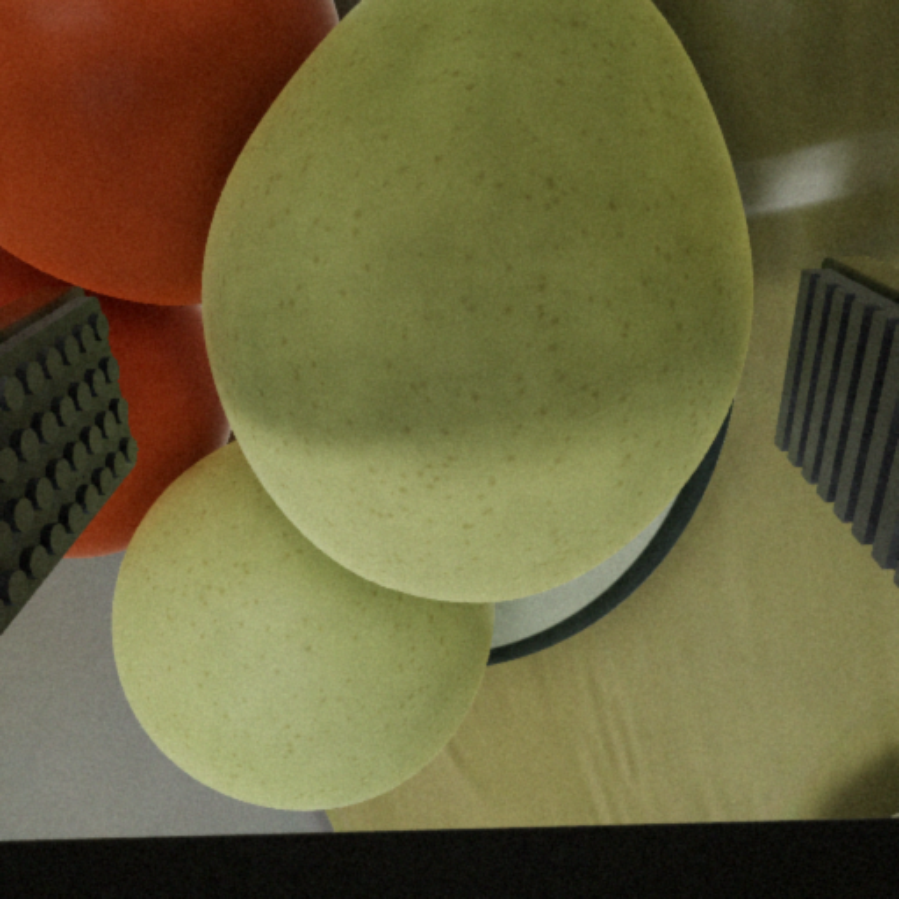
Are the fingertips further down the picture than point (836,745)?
no
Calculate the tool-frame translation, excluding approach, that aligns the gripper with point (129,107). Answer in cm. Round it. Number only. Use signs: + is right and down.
(-4, -3)
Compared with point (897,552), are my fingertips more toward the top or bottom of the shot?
top
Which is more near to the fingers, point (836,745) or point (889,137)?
point (889,137)
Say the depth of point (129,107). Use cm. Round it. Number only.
10
